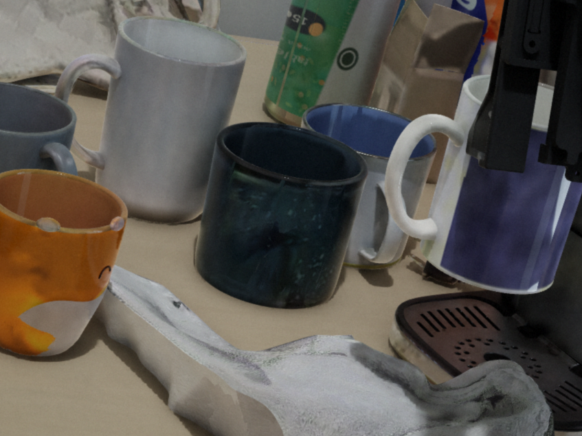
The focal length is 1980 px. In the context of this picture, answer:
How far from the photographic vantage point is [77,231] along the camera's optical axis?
3.700 feet

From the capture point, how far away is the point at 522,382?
1091mm

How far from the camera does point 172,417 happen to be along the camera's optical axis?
1.145m

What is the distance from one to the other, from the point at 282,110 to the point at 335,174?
10.75 inches

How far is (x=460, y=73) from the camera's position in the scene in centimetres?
153.7

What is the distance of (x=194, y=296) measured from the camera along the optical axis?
4.250 feet

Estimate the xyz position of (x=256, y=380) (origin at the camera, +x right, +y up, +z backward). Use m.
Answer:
(-0.019, -0.089, -1.085)

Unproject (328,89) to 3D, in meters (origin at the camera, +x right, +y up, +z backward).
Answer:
(0.030, 0.103, -1.595)

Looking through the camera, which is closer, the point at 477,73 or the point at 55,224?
the point at 55,224

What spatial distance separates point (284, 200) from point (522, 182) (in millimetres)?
272

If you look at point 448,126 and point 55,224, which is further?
point 55,224

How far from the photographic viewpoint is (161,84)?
52.77 inches

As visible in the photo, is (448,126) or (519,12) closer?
(519,12)

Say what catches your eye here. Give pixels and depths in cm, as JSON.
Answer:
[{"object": "orange mug", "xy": [23, 253], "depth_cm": 113.2}, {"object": "dark mug", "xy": [247, 224], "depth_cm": 128.4}]

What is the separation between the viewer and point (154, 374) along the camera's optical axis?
1.185m

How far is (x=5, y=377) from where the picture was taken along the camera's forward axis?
114.6 centimetres

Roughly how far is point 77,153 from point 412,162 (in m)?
0.233

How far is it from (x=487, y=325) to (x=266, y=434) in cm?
26.0
